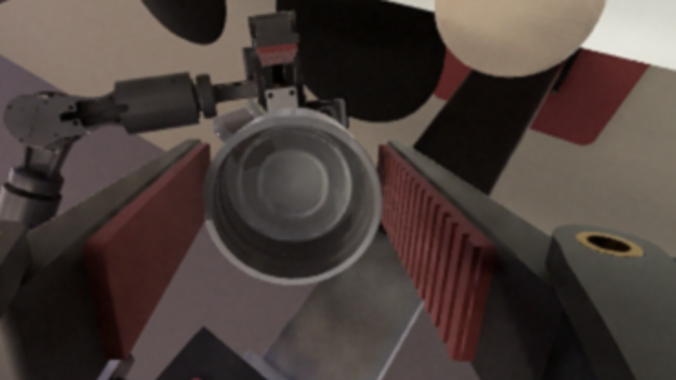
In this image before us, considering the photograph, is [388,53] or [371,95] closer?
[388,53]

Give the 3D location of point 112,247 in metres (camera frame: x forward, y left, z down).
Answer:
(0.052, 0.034, 0.009)

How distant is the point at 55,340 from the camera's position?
44 mm

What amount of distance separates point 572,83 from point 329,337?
938mm

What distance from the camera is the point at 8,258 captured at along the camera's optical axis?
35 mm

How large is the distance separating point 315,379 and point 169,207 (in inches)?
18.08

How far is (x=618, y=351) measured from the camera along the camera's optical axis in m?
0.029

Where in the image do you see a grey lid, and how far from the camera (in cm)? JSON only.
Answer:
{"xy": [284, 190], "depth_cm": 13.6}

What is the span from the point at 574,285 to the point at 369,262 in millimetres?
546

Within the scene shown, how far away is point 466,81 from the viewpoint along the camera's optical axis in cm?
83.2

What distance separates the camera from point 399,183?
0.096 metres

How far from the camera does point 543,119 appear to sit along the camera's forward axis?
3.774 feet

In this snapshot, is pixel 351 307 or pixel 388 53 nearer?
pixel 351 307

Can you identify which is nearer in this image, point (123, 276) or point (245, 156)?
point (123, 276)

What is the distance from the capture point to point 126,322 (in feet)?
0.188

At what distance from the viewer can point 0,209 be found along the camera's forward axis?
476 millimetres

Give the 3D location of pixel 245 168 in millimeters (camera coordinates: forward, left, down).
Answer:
(132, 34, -7)

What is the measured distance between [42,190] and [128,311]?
57.9 centimetres
